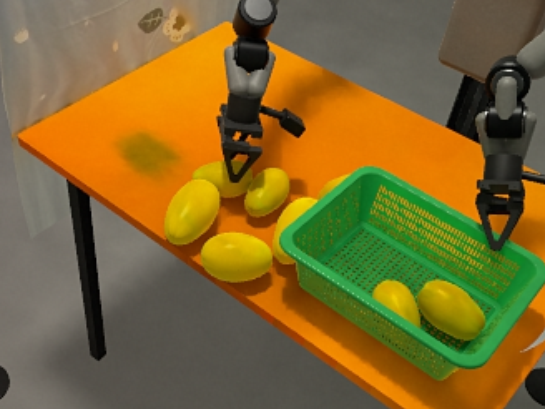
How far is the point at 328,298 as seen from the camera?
1097 mm

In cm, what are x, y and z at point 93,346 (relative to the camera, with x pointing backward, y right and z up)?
(-180.1, -46.5, -37.0)

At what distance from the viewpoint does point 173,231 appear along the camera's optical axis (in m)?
1.122

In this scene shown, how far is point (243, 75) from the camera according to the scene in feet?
3.816

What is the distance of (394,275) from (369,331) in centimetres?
13.1

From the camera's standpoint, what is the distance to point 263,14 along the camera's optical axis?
1.145m

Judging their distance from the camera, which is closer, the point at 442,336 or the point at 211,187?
the point at 442,336

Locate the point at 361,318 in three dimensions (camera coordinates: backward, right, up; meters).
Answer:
(-1.067, 0.133, -0.171)

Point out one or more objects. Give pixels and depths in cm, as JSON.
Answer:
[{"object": "yellow fruit", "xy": [191, 211], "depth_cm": 113.6}, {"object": "green plastic basket", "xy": [366, 188], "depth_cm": 121.3}]

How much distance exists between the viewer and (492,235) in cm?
110.9

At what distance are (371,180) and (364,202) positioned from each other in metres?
0.042

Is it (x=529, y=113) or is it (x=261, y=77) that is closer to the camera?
(x=529, y=113)

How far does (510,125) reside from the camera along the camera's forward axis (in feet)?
3.562

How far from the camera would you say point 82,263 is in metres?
1.578

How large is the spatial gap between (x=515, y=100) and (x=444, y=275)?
0.976 ft

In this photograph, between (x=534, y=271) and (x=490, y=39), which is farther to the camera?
(x=490, y=39)

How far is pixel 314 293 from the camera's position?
1119mm

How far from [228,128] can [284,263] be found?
237 mm
